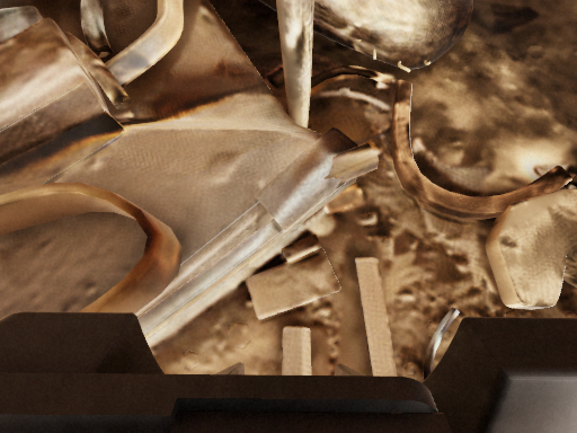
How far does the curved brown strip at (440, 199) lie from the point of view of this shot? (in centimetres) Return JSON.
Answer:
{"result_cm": 21.9}
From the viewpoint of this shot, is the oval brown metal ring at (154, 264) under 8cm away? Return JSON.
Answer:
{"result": false}
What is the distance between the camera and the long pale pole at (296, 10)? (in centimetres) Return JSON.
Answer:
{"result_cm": 14.2}
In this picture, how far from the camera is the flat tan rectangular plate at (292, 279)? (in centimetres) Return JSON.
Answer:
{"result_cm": 20.9}
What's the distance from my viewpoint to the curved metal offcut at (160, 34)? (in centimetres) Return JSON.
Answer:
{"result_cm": 17.5}
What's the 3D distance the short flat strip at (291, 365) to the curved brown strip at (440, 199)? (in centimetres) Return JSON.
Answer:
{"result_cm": 13.4}
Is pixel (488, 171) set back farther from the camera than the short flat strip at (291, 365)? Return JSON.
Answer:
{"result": true}
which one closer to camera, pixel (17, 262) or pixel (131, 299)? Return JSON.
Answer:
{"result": "pixel (131, 299)"}
